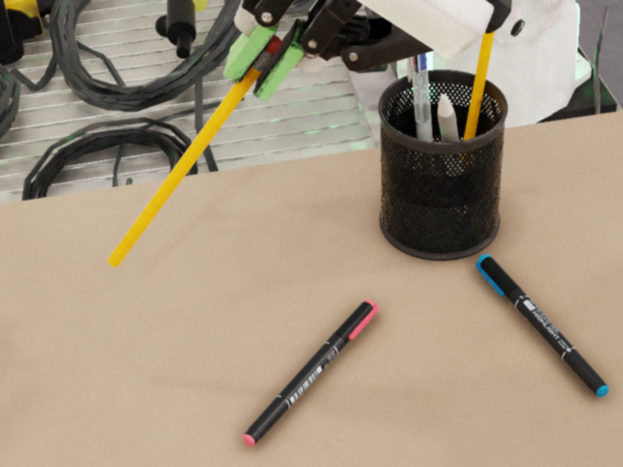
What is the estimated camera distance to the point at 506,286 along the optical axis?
0.78 meters

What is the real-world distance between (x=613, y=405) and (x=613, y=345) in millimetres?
49

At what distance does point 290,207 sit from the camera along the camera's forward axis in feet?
2.84

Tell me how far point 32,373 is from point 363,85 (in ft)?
1.83

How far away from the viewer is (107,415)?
72.9 centimetres

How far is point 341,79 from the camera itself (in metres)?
1.24

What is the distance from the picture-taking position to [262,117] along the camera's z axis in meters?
1.20

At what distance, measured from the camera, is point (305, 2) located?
1343mm

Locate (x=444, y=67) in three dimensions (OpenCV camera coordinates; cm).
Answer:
(12.1, -15.1, 111.5)

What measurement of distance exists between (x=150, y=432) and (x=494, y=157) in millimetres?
276

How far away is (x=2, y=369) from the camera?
76.2cm

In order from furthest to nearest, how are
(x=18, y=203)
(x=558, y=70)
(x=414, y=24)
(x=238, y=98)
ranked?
(x=558, y=70)
(x=18, y=203)
(x=238, y=98)
(x=414, y=24)

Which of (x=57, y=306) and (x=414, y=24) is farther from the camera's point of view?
(x=57, y=306)

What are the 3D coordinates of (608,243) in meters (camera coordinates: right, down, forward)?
(0.199, 0.007, 0.823)

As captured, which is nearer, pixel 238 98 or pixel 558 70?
pixel 238 98

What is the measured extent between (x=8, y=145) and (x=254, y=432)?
0.58 meters

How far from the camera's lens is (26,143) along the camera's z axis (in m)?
1.19
